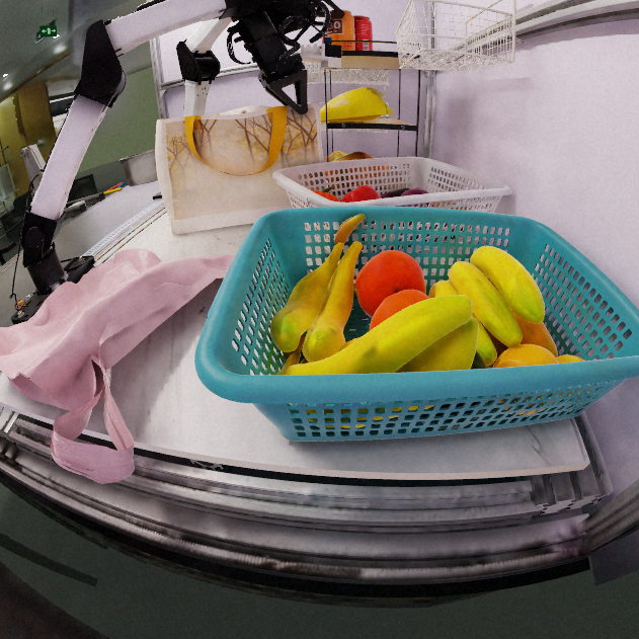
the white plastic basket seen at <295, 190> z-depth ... 42.6 centimeters
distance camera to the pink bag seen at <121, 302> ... 28.5 centimeters
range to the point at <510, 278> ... 24.5 centimeters
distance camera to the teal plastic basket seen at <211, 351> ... 17.2 centimeters
